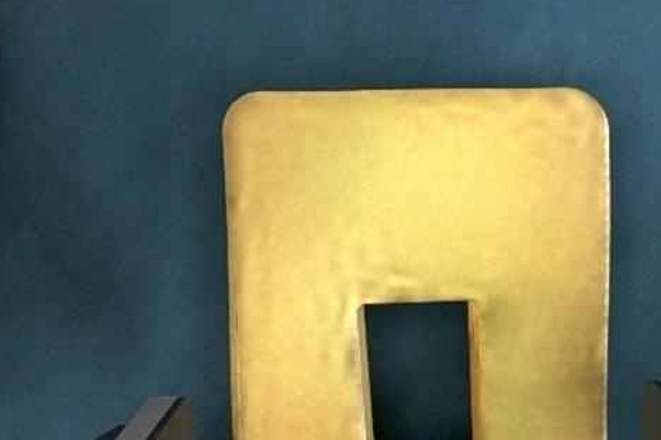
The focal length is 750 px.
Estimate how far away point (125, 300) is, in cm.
16.3
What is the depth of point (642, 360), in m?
0.167
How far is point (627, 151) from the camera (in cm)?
16.3
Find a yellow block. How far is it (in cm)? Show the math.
Location: (425, 218)
Edge pixels: (230, 360), (607, 348)
Span in the image = √((607 - 230)² + (360 - 348)²) = 377 px
Physical span ≈ 7.1 cm
Depth = focal length × physical span / span in the image = 750 × 7.1 / 377 = 14.1 cm
